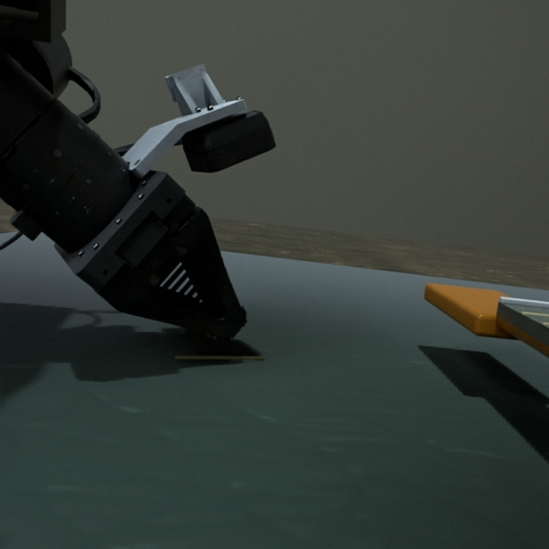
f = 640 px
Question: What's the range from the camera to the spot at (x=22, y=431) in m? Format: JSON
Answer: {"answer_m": 0.250}

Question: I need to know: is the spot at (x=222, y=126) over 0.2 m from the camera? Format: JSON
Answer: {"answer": true}

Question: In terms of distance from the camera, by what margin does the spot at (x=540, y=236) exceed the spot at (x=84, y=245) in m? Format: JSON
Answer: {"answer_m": 1.615}

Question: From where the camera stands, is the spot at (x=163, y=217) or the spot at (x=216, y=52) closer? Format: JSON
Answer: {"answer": "spot at (x=163, y=217)"}

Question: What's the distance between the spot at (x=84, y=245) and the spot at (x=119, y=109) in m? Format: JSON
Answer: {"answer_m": 1.649}

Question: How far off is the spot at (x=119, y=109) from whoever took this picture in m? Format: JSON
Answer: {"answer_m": 1.862}

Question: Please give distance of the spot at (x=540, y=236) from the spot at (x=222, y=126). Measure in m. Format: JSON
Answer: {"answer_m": 1.810}

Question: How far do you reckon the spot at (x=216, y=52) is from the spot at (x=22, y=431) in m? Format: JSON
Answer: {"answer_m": 1.745}

